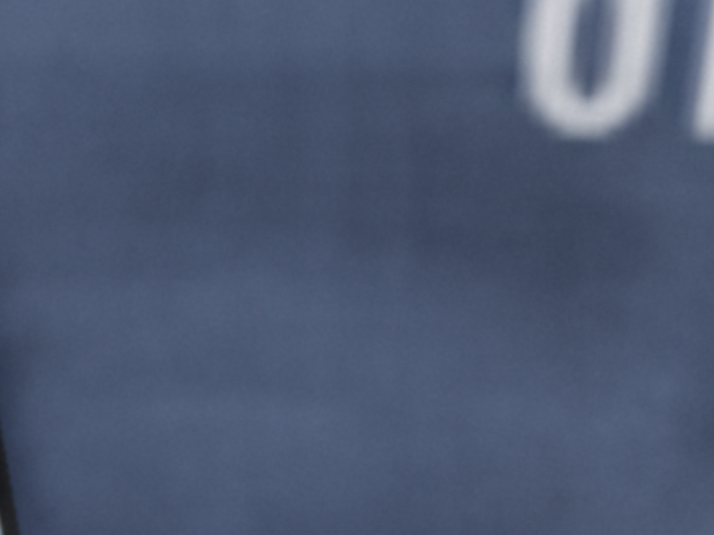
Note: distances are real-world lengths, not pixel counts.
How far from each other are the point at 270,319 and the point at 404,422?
1.5cm

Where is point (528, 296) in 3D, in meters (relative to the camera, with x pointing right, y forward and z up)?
(0.014, 0.083, -0.002)

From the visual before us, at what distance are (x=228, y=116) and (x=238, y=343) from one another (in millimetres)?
20

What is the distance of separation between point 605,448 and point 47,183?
53 millimetres

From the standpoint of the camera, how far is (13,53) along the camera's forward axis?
0.240 ft

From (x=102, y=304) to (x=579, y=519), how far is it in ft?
0.157

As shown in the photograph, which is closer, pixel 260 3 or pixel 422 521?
pixel 260 3

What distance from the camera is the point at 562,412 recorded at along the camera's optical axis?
0.088m

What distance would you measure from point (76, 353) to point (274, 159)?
0.079 ft

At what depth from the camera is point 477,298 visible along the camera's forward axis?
83 mm

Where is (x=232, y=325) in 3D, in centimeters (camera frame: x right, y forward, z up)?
(-1.0, 8.3, -0.5)

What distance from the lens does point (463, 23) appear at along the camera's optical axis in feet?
0.241

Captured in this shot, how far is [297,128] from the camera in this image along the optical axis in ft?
0.250

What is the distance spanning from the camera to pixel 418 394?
87 millimetres

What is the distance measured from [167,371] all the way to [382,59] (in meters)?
0.032

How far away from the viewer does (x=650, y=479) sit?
0.091m

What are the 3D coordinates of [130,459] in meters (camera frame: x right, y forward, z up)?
(-0.020, 0.088, -0.017)

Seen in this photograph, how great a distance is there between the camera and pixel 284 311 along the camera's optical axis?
0.271 feet

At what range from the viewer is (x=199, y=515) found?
0.091m
